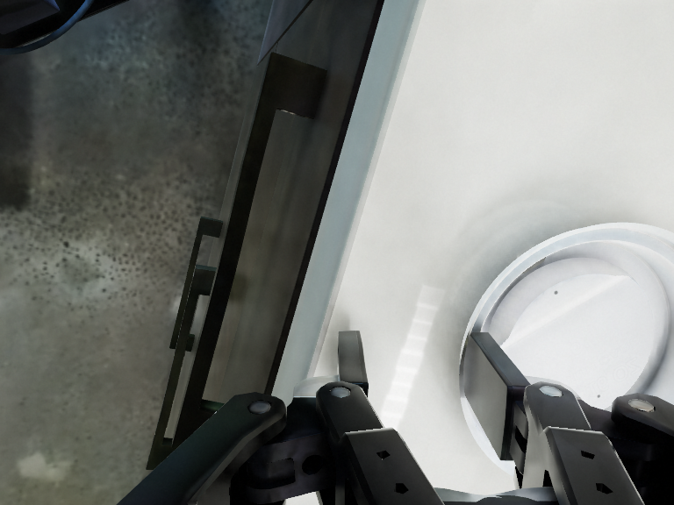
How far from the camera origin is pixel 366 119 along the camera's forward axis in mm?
171

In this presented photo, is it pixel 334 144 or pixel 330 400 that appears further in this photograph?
pixel 334 144

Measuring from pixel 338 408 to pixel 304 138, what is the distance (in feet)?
0.62

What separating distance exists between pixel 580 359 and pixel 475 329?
0.05m

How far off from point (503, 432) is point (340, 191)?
0.306ft

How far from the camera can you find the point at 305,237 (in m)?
0.22

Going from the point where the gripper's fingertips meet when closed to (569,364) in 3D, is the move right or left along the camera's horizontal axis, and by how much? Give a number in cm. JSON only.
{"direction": "right", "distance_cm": 5.7}

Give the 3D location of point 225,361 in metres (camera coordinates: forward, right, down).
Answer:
(0.399, -0.085, 0.084)

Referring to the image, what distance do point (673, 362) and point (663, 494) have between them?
0.263 feet

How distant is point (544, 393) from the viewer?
0.400 feet

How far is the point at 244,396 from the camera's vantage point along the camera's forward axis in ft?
0.39

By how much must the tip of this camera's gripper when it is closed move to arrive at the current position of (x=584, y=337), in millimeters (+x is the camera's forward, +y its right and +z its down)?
(12, 62, -5)

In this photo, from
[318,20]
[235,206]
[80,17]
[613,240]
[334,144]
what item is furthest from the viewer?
[80,17]

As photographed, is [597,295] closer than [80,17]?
Yes

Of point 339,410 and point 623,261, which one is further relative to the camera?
point 623,261

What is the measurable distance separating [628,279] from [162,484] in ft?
0.53

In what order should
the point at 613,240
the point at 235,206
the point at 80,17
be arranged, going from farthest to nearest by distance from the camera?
the point at 80,17 → the point at 235,206 → the point at 613,240

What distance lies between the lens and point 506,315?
17.4 cm

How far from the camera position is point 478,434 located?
0.17 meters

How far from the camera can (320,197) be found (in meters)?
0.21

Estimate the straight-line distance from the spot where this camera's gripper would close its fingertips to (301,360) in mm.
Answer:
38

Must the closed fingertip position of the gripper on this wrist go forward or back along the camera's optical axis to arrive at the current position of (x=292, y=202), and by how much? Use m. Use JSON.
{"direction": "forward", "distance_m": 0.096}

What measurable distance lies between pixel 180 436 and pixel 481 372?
19.9cm

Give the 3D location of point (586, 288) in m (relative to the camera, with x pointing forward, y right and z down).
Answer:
(0.170, 0.082, 0.012)

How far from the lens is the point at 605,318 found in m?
0.18

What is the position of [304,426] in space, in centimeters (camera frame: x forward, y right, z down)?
(11.7, -0.7, 3.9)

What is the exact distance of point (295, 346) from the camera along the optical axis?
19.2 cm
